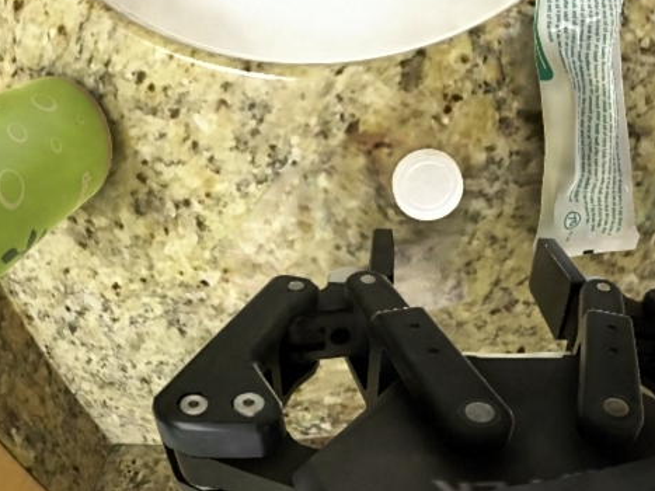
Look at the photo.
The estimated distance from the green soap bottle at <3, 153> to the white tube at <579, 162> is 21.9 centimetres.
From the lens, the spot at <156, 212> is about 22.6 centimetres away.
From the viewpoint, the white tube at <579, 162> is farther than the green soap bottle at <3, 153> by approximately 3.0 centimetres.
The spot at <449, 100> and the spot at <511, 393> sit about 14.0 centimetres from each other.
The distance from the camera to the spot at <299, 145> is 20.2 centimetres.
